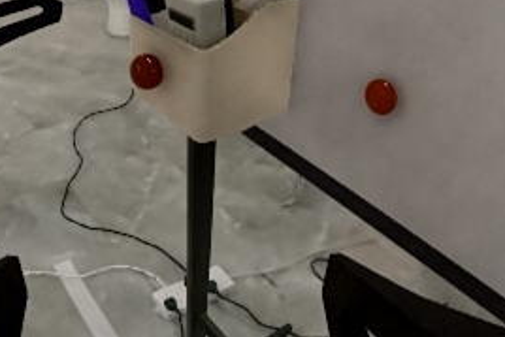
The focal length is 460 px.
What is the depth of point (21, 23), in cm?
30.9
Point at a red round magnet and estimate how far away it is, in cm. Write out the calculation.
Position in the image: (142, 72)
Edge pixels: (146, 52), (146, 89)
Size in pixels = 89 - 52 = 37 px
Real size ≈ 3.0 cm
Depth = focal length · real size / size in pixels = 460 · 3.0 / 37 = 37.3 cm
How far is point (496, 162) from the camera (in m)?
0.253
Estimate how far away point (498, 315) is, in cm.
26.5
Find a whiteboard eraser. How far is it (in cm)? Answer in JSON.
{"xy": [200, 6], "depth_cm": 31.7}
